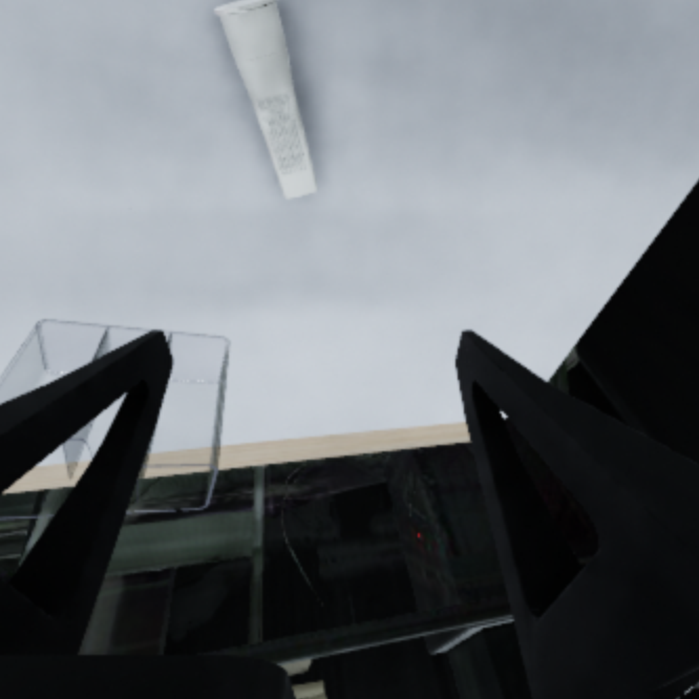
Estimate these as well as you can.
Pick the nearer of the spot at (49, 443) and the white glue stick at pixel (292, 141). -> The spot at (49, 443)
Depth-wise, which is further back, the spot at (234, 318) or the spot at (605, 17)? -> The spot at (234, 318)
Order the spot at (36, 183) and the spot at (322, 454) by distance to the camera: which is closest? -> The spot at (36, 183)
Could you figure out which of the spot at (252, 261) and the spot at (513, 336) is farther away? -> The spot at (513, 336)
